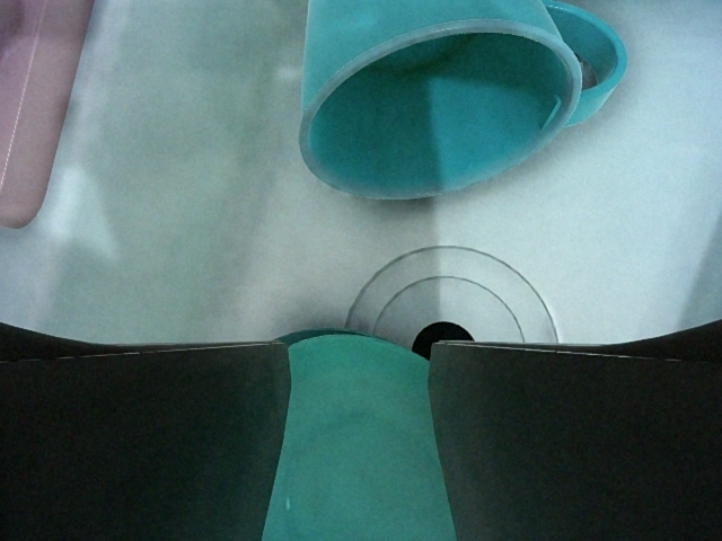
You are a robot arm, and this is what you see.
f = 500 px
### is the spot at pixel (677,298) closer than 10 in to the camera
Answer yes or no.
yes

### Give me the direct distance from the blue cup at (421,90) to the spot at pixel (406,3). Measure in inches. A rough figure will do.
about 2 in

### Which sits closer to the camera, the spot at pixel (37,300) or the spot at pixel (340,419), in this frame?
the spot at pixel (37,300)

### Please report the distance between the lens and the spot at pixel (406,3). Measure in inches. A rough figure will do.
about 3 in

